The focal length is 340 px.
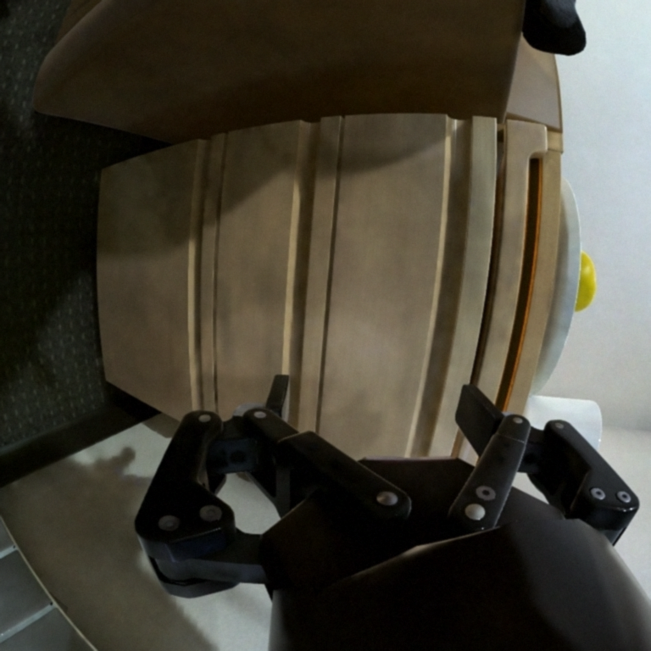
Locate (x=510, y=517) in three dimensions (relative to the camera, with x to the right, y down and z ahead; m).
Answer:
(0.048, 0.050, 0.068)

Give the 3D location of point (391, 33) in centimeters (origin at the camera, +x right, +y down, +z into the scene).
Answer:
(6.0, -26.6, 22.0)

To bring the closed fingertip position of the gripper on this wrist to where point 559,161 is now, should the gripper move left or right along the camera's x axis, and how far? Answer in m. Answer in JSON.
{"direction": "right", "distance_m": 0.175}

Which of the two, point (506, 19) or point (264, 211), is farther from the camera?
point (264, 211)

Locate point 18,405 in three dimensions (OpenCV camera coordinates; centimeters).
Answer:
(-55.4, 14.4, 41.3)

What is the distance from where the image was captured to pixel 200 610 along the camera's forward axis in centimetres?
24.6

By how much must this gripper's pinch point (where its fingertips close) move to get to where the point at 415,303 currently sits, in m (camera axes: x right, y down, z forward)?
(0.051, -0.050, 0.104)

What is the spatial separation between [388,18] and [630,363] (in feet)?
3.128

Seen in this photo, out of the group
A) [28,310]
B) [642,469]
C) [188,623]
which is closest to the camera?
[188,623]

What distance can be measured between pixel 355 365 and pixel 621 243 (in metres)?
0.822

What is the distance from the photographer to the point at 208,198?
0.349 m

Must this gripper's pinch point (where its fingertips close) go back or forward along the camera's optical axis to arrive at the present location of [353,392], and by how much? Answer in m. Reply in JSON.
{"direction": "forward", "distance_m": 0.144}

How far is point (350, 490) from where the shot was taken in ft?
0.236

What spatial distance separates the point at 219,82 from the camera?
0.334 m

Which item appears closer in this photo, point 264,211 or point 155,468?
point 264,211

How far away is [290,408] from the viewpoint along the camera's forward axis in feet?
1.197

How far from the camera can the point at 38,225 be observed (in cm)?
41.4

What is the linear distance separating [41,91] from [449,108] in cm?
56.8

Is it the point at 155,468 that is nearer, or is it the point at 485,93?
the point at 485,93

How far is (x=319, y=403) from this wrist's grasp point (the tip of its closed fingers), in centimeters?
18.0

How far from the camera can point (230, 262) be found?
35.1 centimetres

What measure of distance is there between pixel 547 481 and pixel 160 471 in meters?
0.139

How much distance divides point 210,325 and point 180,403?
0.142 meters

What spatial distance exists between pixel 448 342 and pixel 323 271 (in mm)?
130

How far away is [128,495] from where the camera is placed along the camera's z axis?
393mm

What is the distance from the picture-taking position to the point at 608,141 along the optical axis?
55.8cm

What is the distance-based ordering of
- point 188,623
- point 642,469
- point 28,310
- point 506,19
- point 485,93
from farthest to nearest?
point 642,469
point 28,310
point 485,93
point 188,623
point 506,19
